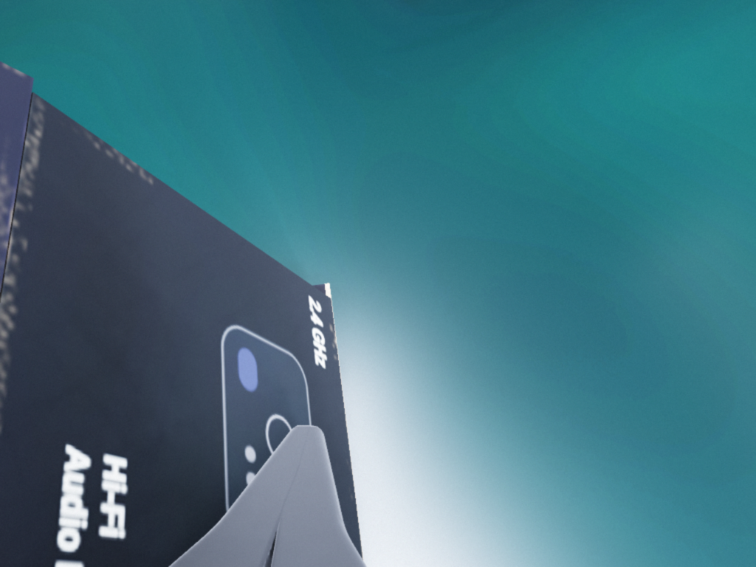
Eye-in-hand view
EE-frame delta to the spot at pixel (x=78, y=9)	Left by 12 cm; up by 4 cm; forward by 23 cm
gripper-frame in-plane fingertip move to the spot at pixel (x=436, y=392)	Right by 3 cm; down by 5 cm
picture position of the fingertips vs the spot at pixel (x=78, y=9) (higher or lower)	Lower
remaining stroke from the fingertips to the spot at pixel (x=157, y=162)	16 cm
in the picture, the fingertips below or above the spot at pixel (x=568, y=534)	Above
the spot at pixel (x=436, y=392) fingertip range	10 cm
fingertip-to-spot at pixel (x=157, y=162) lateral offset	Left by 7 cm
